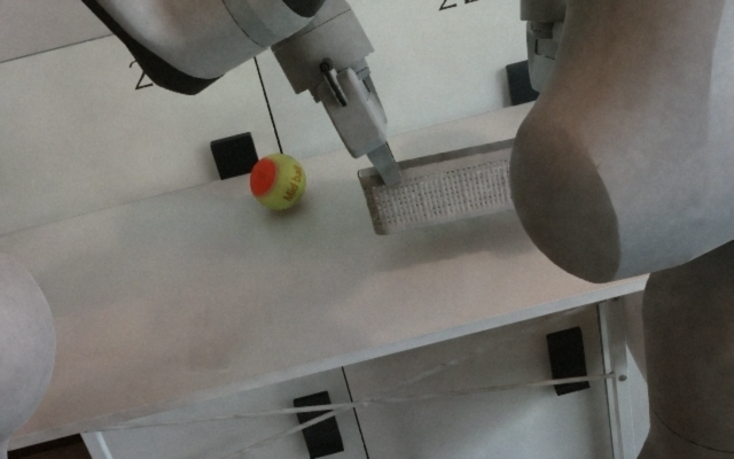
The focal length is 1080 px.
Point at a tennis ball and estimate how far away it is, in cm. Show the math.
Pixel: (275, 174)
Edge pixels: (258, 161), (297, 201)
Size in the image = √((297 - 258)² + (201 - 161)²) = 56 px
Real size ≈ 6.5 cm
Distance from the camera = focal length · real size / size in the image = 1080 · 6.5 / 56 = 125.4 cm
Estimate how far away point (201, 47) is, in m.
0.935
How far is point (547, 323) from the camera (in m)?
1.513
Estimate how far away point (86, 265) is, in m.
1.251
